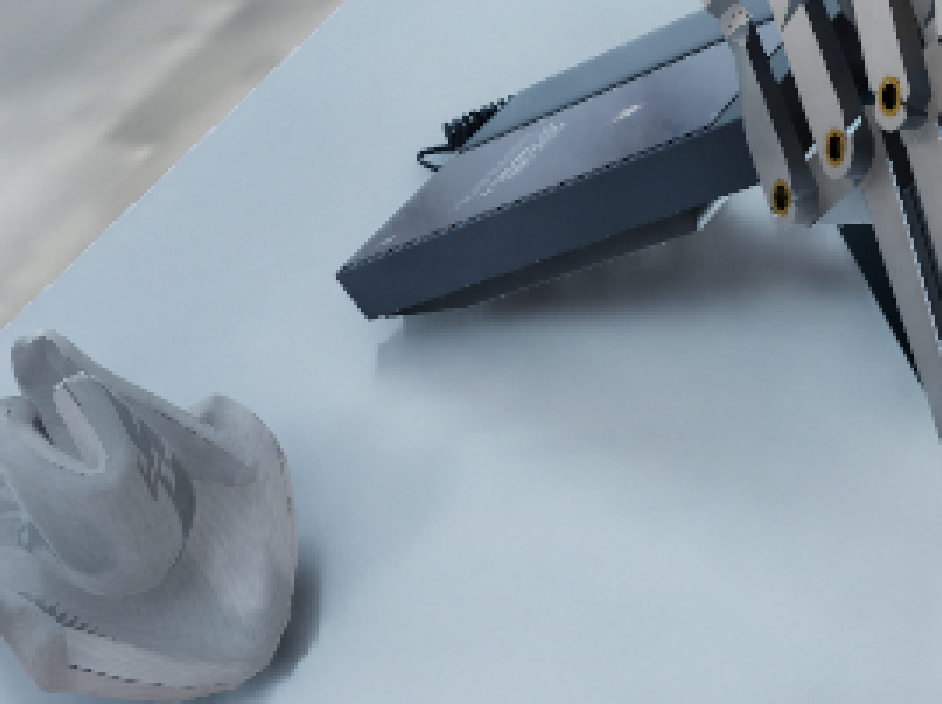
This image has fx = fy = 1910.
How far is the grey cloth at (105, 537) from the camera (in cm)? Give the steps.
Actual size: about 8.9 cm
Edges: (46, 692), (160, 397)
Size in the image = sqrt((160 - 46)^2 + (692 - 397)^2) = 316 px
Depth = focal length * actual size / size in the image = 1910 * 8.9 / 316 = 53.8 cm
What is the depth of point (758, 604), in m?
0.507
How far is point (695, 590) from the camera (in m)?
0.516
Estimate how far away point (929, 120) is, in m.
0.278
